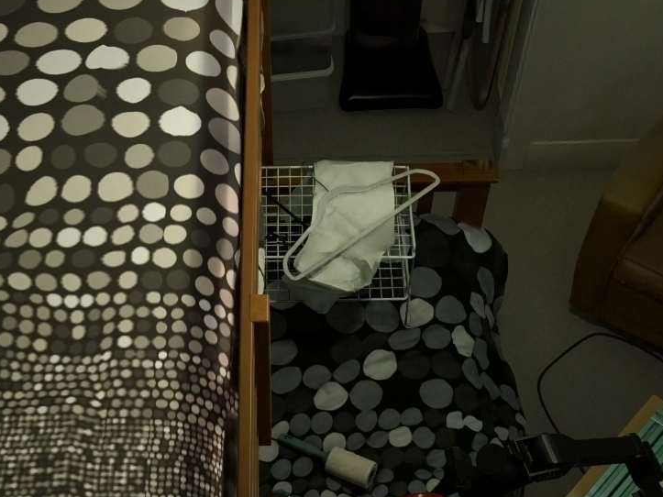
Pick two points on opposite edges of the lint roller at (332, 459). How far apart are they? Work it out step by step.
Actual span ≈ 23.5 cm
Opposite edges: (278, 437), (374, 476)
Apparent span = sqrt((374 - 278)^2 + (476 - 437)^2) = 104 px
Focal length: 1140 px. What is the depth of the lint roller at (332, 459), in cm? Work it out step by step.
Depth = focal length * actual span / apparent span = 1140 * 23.5 / 104 = 257.6 cm
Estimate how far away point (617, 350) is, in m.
3.64
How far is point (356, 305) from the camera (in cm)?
283.1
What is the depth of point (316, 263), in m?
2.48
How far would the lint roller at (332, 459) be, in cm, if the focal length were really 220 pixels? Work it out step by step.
Depth = focal length * actual span / apparent span = 220 * 23.5 / 104 = 49.7 cm
